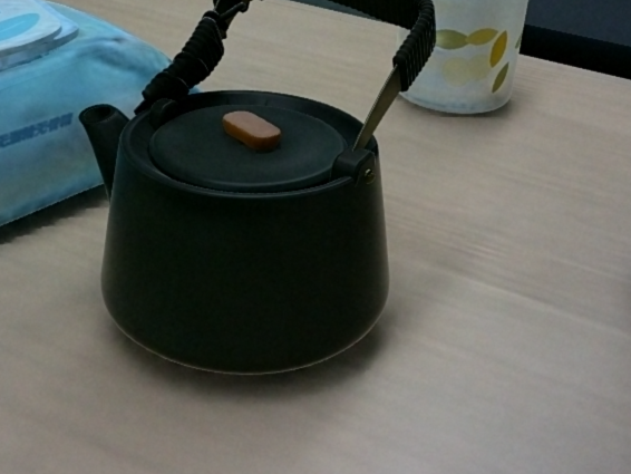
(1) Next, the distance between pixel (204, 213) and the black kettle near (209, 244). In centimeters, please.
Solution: 0.9
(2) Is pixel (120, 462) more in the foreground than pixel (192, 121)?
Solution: yes
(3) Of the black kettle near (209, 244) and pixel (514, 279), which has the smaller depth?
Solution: black kettle near (209, 244)
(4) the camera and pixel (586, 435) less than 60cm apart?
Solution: yes
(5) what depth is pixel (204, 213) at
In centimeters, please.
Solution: 24.9
